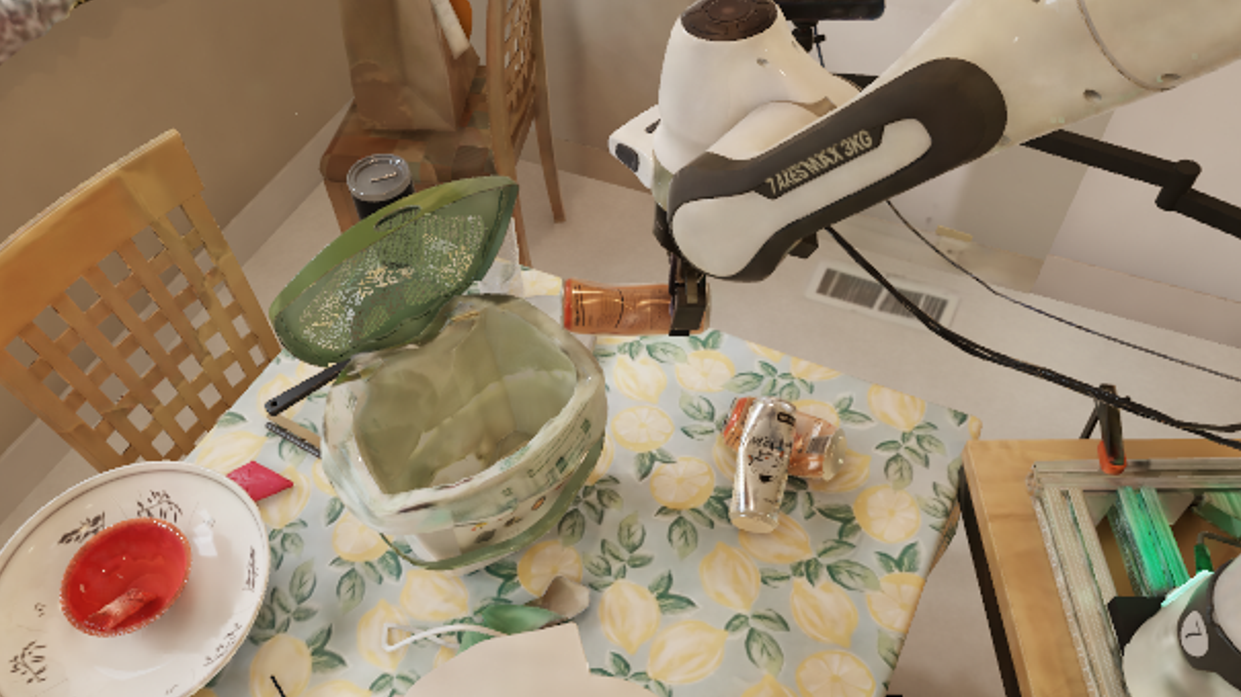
Exceeds 20 cm in width: the pale green container near (x=499, y=363)? True or false?
Answer: true
Is the chair near (x=66, y=232) nearer to the camera than the orange can near (x=622, y=318), or the other way round?
Answer: orange can
How far is it from the paper bag near (x=386, y=48) over to the pale green container near (x=499, y=363)? Report lengths in cm. Number only.
Answer: 116.5
